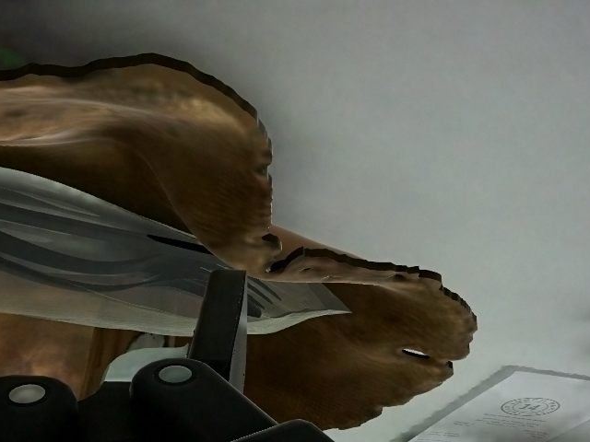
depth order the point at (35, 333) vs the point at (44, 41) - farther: the point at (35, 333)
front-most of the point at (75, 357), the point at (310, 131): the point at (310, 131)
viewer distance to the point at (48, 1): 22.8 cm
